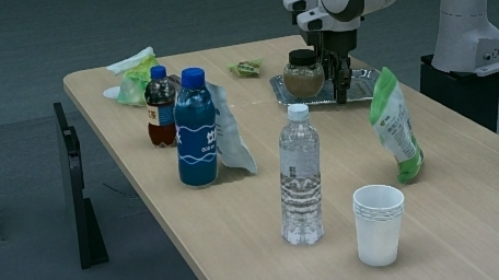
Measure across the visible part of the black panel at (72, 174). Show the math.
True size: about 55.7 cm
Edge pixels: (54, 102), (95, 264)
Size in the image = sqrt((95 - 54)^2 + (264 - 102)^2) = 167 px
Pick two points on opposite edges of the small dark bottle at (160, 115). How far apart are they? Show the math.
True size: about 12.7 cm
Edge pixels: (158, 79), (163, 143)
Size in the image = sqrt((163 - 158)^2 + (143 - 79)^2) = 64 px
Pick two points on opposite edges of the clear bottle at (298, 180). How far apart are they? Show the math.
True size: about 6.1 cm
Edge pixels: (280, 181), (320, 180)
Size in the image = sqrt((320 - 280)^2 + (181 - 180)^2) = 40 px
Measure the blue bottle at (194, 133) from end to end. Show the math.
True size: about 17.8 cm
Edge pixels: (193, 88), (197, 186)
Size in the image = sqrt((197 - 193)^2 + (186 - 88)^2) = 98 px
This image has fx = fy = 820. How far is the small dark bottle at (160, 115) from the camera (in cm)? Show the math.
Distance = focal length * true size / size in the image = 820 * 12.7 / 64 = 162.7 cm
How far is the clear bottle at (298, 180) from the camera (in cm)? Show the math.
Distance = focal length * true size / size in the image = 820 * 6.1 / 40 = 125.0 cm
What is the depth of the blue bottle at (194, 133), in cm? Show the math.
Distance = focal length * true size / size in the image = 820 * 17.8 / 98 = 148.9 cm
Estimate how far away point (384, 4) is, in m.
1.615
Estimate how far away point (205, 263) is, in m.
1.209
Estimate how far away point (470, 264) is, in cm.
119.9
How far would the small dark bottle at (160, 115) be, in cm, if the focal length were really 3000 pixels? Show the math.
Distance = focal length * true size / size in the image = 3000 * 12.7 / 64 = 595.3 cm
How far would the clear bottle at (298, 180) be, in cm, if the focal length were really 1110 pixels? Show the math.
Distance = focal length * true size / size in the image = 1110 * 6.1 / 40 = 169.3 cm
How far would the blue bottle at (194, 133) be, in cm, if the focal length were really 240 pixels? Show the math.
Distance = focal length * true size / size in the image = 240 * 17.8 / 98 = 43.6 cm
